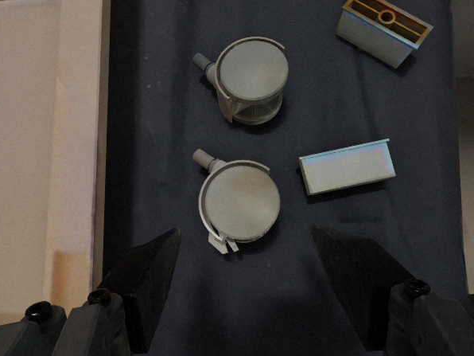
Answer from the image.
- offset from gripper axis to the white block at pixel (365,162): 7.7 centimetres to the right, 2.3 centimetres up
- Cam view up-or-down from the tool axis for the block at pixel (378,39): up
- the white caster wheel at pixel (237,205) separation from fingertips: 2.2 centimetres
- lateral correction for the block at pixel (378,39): 9.4 centimetres to the right
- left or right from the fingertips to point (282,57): right
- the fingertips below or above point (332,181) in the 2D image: below
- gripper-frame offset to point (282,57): 2.4 centimetres to the right, 8.6 centimetres up, 6.5 centimetres forward
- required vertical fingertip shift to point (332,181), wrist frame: 1.3 centimetres up
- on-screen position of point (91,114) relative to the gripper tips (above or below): above
